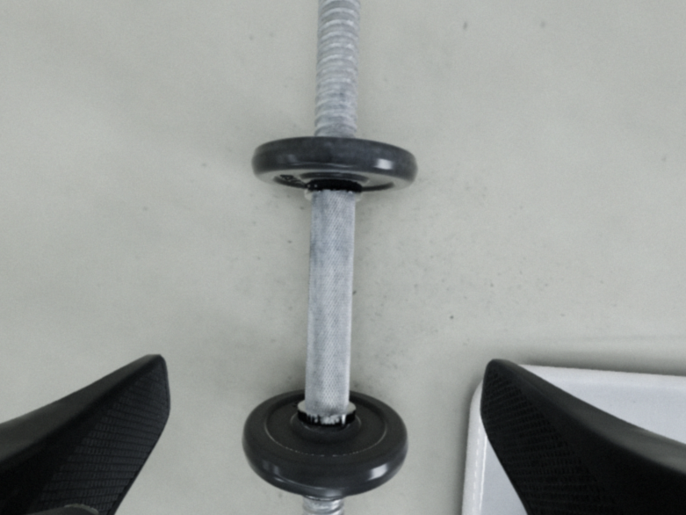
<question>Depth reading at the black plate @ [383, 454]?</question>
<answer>Looks like 182 millimetres.</answer>
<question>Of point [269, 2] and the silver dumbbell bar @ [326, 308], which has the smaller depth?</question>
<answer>Looks like the silver dumbbell bar @ [326, 308].</answer>
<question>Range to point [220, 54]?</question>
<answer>275 millimetres or so.</answer>
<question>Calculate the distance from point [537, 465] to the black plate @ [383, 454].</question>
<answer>~105 millimetres</answer>
